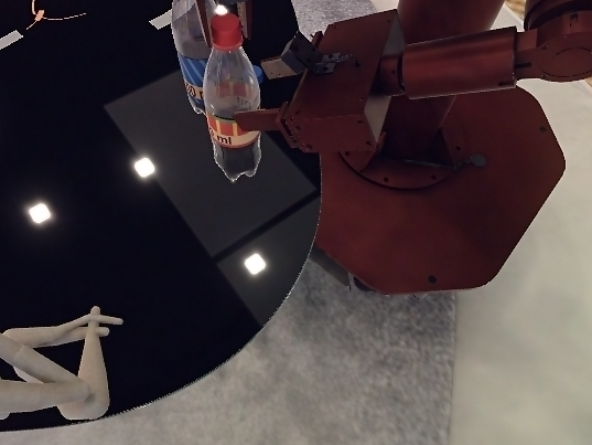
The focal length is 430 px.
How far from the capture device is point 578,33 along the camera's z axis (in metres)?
0.293

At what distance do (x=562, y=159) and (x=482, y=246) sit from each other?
26.5 cm

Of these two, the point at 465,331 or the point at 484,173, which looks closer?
the point at 484,173

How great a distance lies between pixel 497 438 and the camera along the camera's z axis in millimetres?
811

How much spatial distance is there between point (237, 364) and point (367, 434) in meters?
0.274

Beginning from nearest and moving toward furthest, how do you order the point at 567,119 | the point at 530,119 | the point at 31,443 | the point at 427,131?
the point at 427,131 → the point at 31,443 → the point at 530,119 → the point at 567,119

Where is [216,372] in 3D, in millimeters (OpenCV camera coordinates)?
(-155, 292, 837)

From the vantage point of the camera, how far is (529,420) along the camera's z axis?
828 millimetres

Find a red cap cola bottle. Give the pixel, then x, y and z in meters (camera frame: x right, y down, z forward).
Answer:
(226, 92), at (-0.072, -0.135, 0.439)

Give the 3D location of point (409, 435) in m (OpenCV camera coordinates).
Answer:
(0.209, 0.391, 0.801)

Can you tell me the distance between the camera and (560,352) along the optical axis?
88.8 cm

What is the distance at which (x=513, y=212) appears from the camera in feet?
2.481

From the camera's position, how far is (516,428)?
0.820m

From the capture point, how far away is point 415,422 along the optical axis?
2.664 ft

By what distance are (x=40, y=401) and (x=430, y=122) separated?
632mm

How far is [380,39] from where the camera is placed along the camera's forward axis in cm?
38.9

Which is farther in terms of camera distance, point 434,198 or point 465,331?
point 465,331

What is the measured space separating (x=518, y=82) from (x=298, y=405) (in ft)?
3.517
